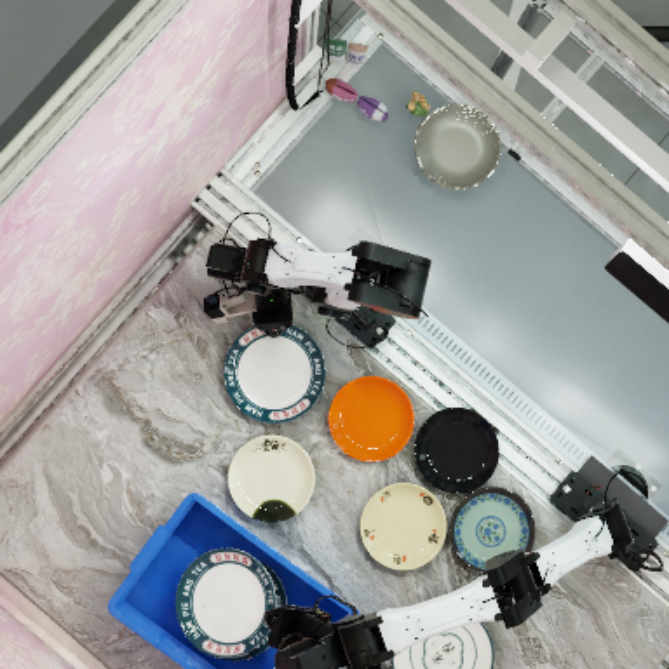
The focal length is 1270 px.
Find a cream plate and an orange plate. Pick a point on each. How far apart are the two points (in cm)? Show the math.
Cream plate: pixel (262, 471), depth ≈ 222.4 cm
Orange plate: pixel (373, 406), depth ≈ 224.8 cm
Gap across the image ≈ 22.5 cm
Depth gap = 224.8 - 222.4 = 2.4 cm
Total distance = √(gap across the image² + depth gap²) = √(22.5² + 2.4²) = 22.6 cm
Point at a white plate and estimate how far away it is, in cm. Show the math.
Position in the image: (253, 364)
Opposite edges: (223, 374), (325, 374)
Size in pixels = 325 - 223 = 102 px
Physical size ≈ 18.0 cm
Distance = focal length · physical size / size in pixels = 1270 · 18.0 / 102 = 224.1 cm
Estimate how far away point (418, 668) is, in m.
2.208
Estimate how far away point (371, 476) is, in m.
2.241
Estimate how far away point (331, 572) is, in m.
2.221
